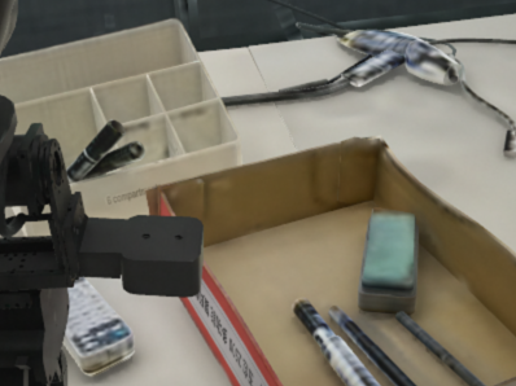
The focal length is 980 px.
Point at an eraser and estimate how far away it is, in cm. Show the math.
Position in the image: (379, 261)
Opposite edges: (363, 258), (417, 263)
Size in the image = sqrt((417 - 363)^2 + (263 - 258)^2) = 54 px
Physical size ≈ 4.5 cm
Depth = focal length * physical size / size in the image = 980 * 4.5 / 54 = 81.7 cm
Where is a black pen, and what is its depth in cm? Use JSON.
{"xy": [387, 368], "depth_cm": 74.9}
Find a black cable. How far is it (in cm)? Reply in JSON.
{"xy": [298, 93], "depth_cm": 111.9}
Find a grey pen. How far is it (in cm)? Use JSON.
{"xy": [455, 363], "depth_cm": 75.0}
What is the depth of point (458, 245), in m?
0.82
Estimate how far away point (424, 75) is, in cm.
112.6
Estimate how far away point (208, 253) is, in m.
0.90
